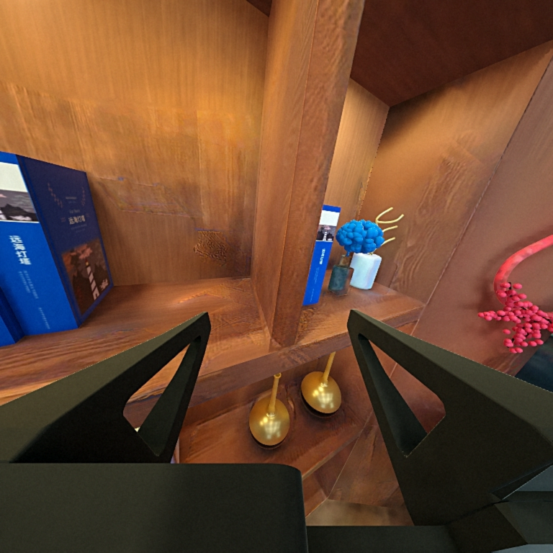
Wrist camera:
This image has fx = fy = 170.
what's the real distance the artificial blue flower near (364, 241) to the pink ring decoration near (518, 309) around 17.1 inches
What's the distance to the spot at pixel (99, 340) from the camera position? around 9.1 inches
Which object has the greater depth, the spot at pixel (319, 378) or the pink ring decoration near (518, 309)? the spot at pixel (319, 378)
In this image, which is closer: the gold ornament near (261, 425) or the artificial blue flower near (364, 241)? the artificial blue flower
Please compare the spot at pixel (325, 264) and the dark vase near (338, 274) and say which is nearer to the camera. the spot at pixel (325, 264)
